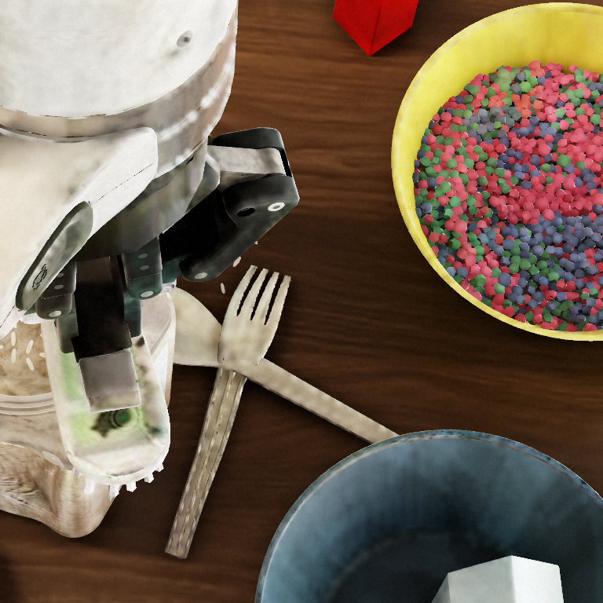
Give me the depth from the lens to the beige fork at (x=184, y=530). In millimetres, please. 971 mm
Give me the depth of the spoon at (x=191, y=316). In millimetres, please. 1010 mm
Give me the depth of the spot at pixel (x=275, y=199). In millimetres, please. 668 mm
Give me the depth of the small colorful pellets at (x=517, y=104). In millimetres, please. 1033 mm
